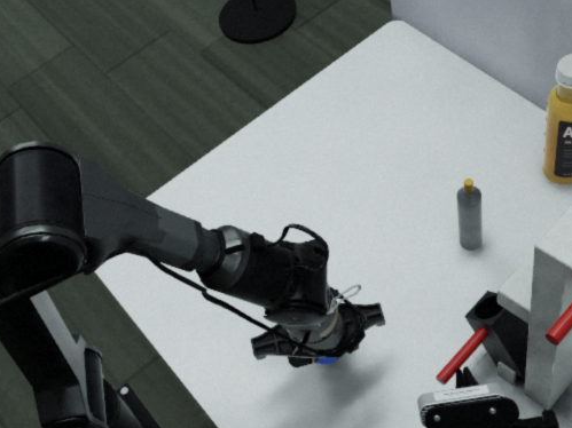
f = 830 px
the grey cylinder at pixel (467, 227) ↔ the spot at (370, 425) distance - 257 millimeters.
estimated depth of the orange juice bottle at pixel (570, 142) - 985 millimeters.
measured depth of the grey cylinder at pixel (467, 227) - 988 millimeters.
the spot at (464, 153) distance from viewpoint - 1118 millimeters.
